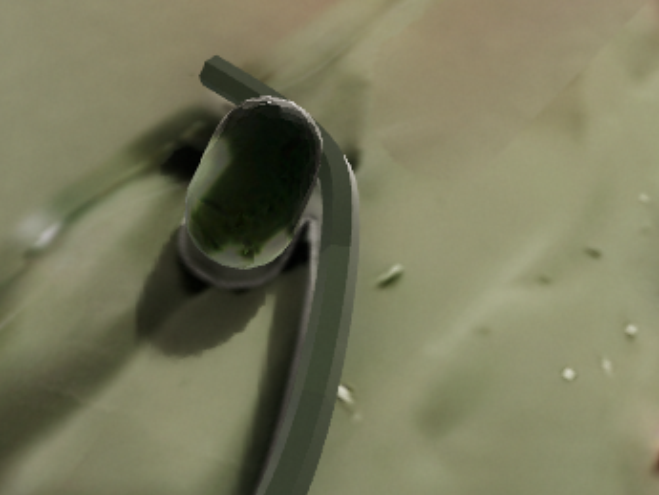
Estimate the distance from the camera to point 302,199. Tell me briefly.
=> 24.5cm.
Estimate the distance from the camera to point 327,362. Tell me briefly.
=> 20.7cm.
Estimate the distance from the camera to point 230,264. Tell me briefly.
=> 24.4cm.
Estimate the distance from the camera to point 327,266. Tell me briefly.
=> 22.4cm.
